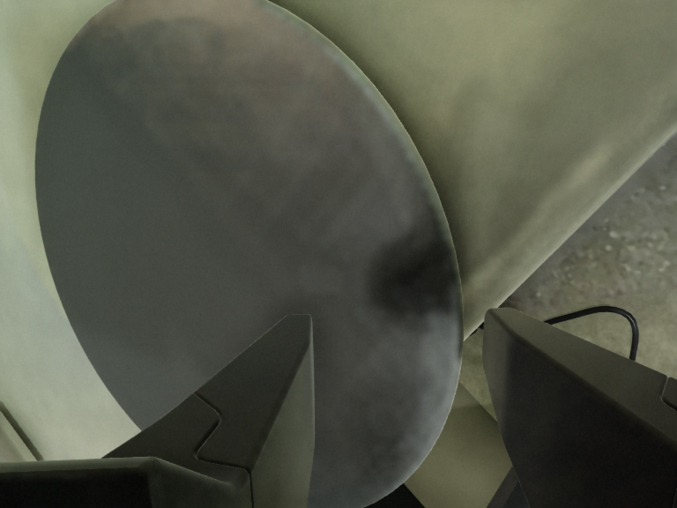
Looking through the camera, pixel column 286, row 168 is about 116mm away.
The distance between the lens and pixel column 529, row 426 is 90mm.
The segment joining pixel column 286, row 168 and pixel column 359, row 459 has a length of 58mm.
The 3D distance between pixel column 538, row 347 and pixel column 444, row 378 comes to 28mm.
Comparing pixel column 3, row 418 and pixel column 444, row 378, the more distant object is pixel column 3, row 418.
